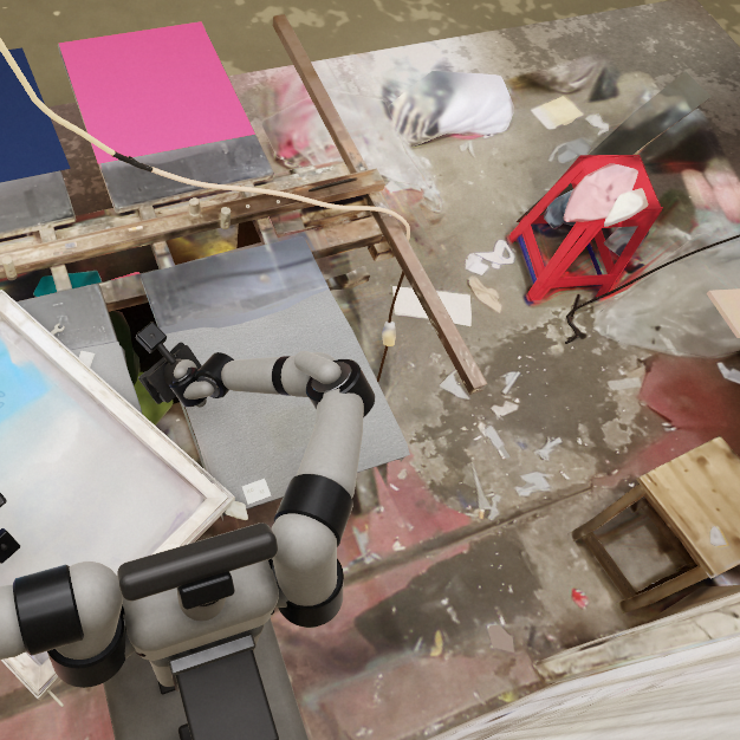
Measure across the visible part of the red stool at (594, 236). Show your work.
Actual span ≈ 40.9 cm
Endpoints: (546, 193), (626, 265)
Apparent span = √((626 − 546)² + (265 − 193)²) = 108 px
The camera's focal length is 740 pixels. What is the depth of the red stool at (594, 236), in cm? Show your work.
Distance = focal length × actual span ÷ apparent span = 740 × 40.9 ÷ 108 = 280.2 cm
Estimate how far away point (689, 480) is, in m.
2.041
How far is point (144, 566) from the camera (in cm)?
80.6
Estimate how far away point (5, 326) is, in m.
1.581
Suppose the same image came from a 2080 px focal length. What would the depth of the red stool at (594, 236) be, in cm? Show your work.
Distance = focal length × actual span ÷ apparent span = 2080 × 40.9 ÷ 108 = 787.7 cm
